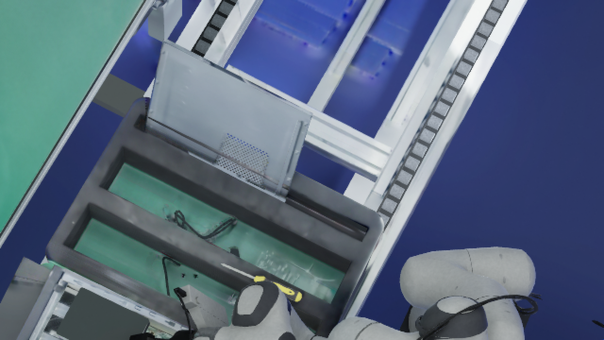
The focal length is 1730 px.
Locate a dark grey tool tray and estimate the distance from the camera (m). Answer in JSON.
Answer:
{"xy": [306, 226], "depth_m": 3.542}

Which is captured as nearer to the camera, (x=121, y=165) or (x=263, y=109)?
(x=263, y=109)

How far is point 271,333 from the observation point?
10.097 feet

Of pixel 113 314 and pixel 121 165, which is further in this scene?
pixel 121 165

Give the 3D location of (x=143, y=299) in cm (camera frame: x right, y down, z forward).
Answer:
(-31.7, 26.0, 347.5)

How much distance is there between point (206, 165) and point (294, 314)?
51.1cm

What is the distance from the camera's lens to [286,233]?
3.572 metres

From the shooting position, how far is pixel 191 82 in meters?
3.470

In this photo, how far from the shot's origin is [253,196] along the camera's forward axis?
3.556 meters

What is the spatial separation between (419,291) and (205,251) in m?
0.510

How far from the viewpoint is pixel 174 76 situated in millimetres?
3480

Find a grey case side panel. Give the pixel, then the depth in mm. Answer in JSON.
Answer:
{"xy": [234, 102], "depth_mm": 3454}

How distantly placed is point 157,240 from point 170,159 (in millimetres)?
171

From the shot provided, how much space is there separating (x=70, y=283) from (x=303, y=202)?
1.810 ft

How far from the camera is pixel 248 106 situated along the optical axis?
344.2 centimetres

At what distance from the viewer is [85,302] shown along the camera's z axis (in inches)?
129.08

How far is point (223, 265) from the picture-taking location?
11.484 feet

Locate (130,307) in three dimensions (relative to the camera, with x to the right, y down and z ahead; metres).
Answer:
(-0.325, 0.261, 3.293)

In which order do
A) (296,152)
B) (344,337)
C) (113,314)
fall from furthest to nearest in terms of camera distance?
(296,152), (113,314), (344,337)
